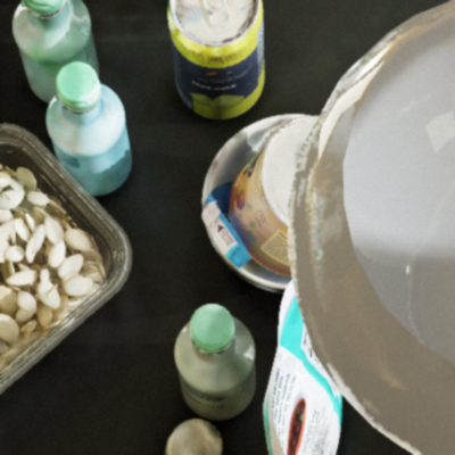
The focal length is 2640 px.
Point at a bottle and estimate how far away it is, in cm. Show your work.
Pixel: (233, 378)
Endpoints: (178, 374), (254, 364)
Apparent size = sqrt((254 - 178)**2 + (374 - 364)**2) = 77 px
Physical size ~ 4.6 cm
Distance = focal length * physical size / apparent size = 2640 * 4.6 / 77 = 157.7 cm
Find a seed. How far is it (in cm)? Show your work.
Pixel: (21, 279)
Endpoints: (6, 280), (37, 275)
Apparent size = sqrt((37 - 6)**2 + (280 - 275)**2) = 31 px
Physical size ~ 1.9 cm
Distance = focal length * physical size / apparent size = 2640 * 1.9 / 31 = 161.8 cm
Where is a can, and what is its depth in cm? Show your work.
Pixel: (203, 79)
Endpoints: (172, 59), (263, 59)
Apparent size = 263 - 172 = 91 px
Physical size ~ 5.7 cm
Distance = focal length * physical size / apparent size = 2640 * 5.7 / 91 = 165.4 cm
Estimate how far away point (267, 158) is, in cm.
161.2
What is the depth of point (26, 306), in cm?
163.8
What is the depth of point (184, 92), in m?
1.699
